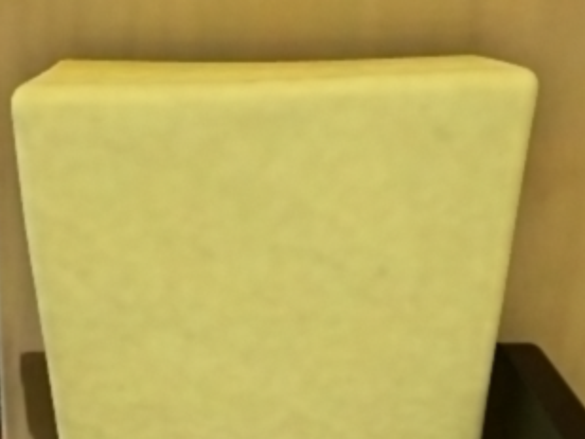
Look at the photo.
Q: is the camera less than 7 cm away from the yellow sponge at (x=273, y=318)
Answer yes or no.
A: no
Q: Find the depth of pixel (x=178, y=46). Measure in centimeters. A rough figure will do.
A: 10 cm
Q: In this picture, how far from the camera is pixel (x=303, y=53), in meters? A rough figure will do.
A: 0.10 m
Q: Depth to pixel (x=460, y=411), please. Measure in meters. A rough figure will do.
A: 0.10 m
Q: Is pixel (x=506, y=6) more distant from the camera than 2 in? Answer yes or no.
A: yes
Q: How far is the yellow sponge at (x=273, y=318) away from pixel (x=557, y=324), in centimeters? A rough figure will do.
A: 6 cm
